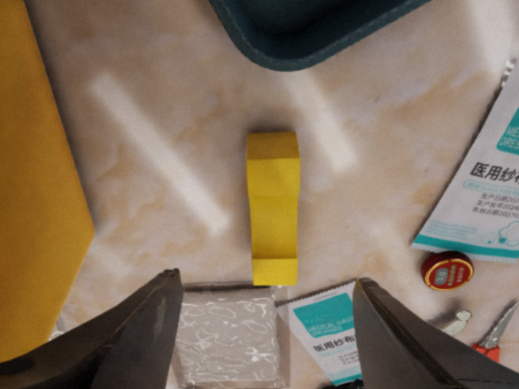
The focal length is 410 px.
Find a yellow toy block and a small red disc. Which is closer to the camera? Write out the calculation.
Yellow toy block: at (264, 179), depth ≈ 18.0 cm
Small red disc: at (456, 273), depth ≈ 22.9 cm
Comparison: 18.0 < 22.9
Closer: yellow toy block
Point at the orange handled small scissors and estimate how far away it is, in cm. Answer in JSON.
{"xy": [493, 336], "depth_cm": 26.6}
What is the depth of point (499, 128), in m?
0.182
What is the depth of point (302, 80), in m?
0.179
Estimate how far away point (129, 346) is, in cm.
10.0
